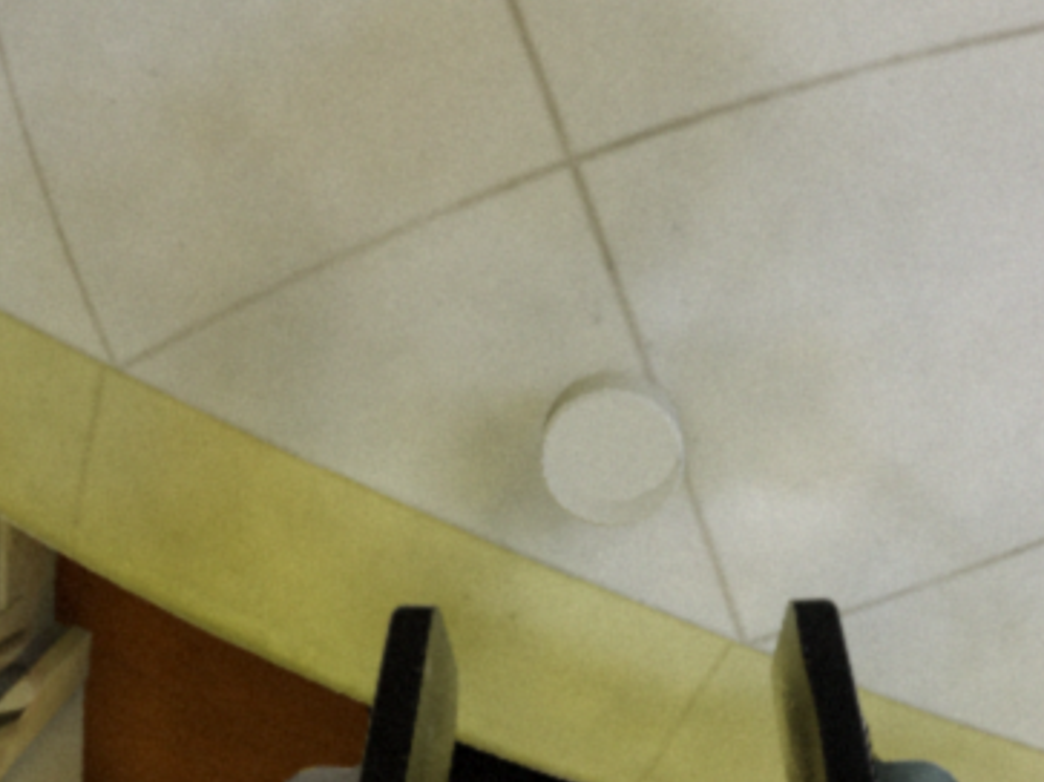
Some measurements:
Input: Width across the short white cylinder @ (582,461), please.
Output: 26 millimetres
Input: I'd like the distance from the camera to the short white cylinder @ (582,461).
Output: 144 millimetres
